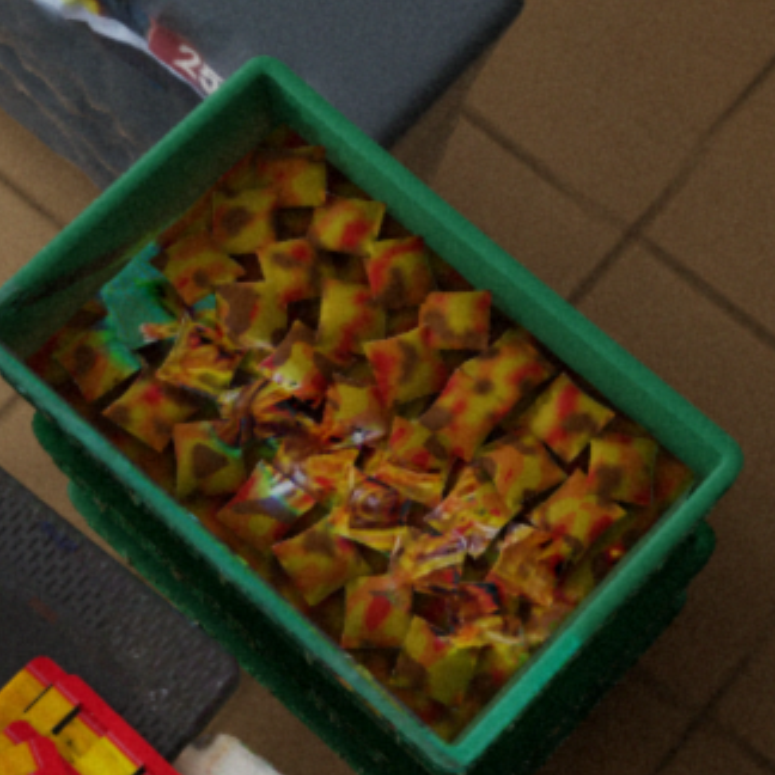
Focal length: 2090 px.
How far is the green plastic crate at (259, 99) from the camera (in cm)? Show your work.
Physical size ~ 61.0 cm
Edges: (117, 180), (603, 626)
Size in the image = sqrt((603 - 117)**2 + (626 - 180)**2) = 660 px
Distance = focal length * physical size / size in the image = 2090 * 61.0 / 660 = 193.2 cm
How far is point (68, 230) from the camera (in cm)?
190.6
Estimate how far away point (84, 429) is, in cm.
185.6
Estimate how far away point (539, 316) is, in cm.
195.6
